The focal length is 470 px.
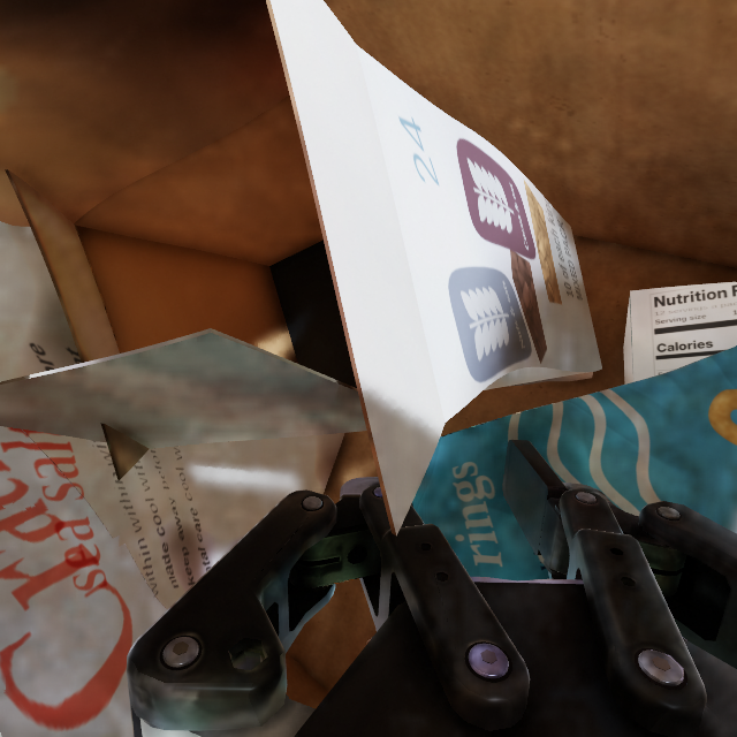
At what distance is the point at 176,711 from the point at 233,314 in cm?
19.2

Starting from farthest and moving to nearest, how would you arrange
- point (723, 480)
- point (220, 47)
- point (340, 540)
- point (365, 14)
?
1. point (365, 14)
2. point (723, 480)
3. point (340, 540)
4. point (220, 47)

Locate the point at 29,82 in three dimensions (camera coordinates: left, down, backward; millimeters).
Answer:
(62, -52, -86)

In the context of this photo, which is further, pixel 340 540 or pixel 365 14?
pixel 365 14

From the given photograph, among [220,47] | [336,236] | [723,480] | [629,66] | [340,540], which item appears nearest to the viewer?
[336,236]

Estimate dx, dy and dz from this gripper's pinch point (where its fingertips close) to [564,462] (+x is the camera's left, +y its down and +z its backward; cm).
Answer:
(-4.6, 0.3, -1.1)

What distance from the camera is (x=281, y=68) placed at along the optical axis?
0.338 feet

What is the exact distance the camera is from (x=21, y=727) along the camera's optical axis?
0.154 metres

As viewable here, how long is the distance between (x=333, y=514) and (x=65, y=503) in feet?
0.479

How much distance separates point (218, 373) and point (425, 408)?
40mm

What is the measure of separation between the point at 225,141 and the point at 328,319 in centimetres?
12.4

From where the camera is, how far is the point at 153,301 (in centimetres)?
20.2

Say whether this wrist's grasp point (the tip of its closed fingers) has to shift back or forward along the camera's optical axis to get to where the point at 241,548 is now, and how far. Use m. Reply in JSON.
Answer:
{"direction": "back", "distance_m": 0.072}

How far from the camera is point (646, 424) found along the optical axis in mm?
179

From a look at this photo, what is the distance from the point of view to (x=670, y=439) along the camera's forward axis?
17.7 cm

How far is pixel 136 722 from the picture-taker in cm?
7.5

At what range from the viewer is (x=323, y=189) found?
0.062 meters

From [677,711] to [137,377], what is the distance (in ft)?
0.312

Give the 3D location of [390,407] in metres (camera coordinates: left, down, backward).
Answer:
(-0.003, 0.006, -0.072)

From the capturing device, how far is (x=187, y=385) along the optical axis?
84 mm

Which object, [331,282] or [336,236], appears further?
[331,282]

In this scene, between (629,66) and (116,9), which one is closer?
(116,9)

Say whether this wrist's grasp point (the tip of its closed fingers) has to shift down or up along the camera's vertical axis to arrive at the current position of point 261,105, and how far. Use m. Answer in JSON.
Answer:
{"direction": "up", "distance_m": 0.099}

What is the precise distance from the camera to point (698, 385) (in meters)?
0.186

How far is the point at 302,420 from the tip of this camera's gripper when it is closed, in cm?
7.9

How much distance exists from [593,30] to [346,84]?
161mm

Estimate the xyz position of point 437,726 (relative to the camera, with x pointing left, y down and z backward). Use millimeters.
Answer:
(-10, 50, -66)
